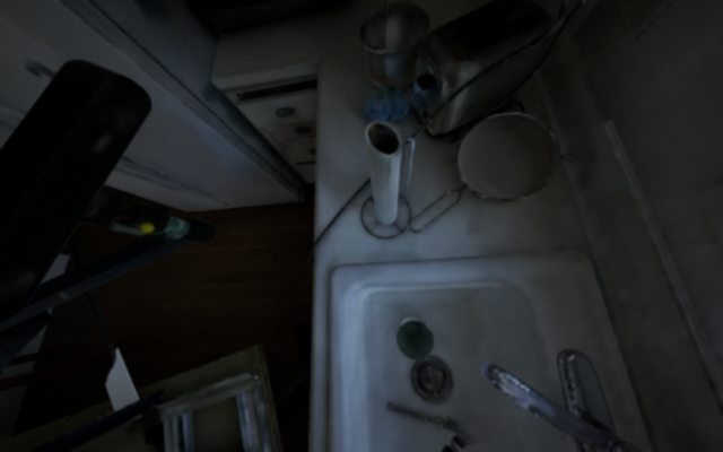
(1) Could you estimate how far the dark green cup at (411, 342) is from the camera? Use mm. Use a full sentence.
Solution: The distance between the lens and the dark green cup at (411, 342) is 580 mm.
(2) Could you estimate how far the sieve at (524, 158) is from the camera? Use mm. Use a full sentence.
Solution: The distance between the lens and the sieve at (524, 158) is 488 mm.
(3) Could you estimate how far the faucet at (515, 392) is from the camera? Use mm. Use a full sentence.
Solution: The distance between the lens and the faucet at (515, 392) is 277 mm.
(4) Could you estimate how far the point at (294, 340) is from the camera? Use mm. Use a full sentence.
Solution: The distance between the lens and the point at (294, 340) is 1360 mm.
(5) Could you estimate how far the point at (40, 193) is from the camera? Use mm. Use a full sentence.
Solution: The distance between the lens and the point at (40, 193) is 124 mm.
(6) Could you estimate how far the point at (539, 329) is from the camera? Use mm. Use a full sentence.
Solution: The distance between the lens and the point at (539, 329) is 417 mm.
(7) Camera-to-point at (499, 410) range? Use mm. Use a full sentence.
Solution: The picture puts the point at (499, 410) at a depth of 533 mm.
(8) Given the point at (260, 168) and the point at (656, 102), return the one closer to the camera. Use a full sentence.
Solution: Of the point at (260, 168) and the point at (656, 102), the shallower in depth is the point at (656, 102).
